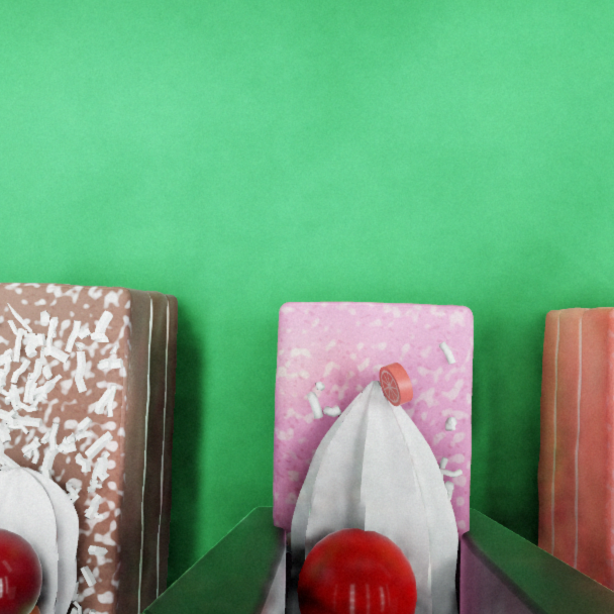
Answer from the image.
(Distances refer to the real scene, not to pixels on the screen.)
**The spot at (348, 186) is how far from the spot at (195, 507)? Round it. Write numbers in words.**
Six centimetres.

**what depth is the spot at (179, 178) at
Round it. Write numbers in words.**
Thirteen centimetres.

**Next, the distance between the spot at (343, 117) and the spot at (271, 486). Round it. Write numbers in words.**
Seven centimetres.

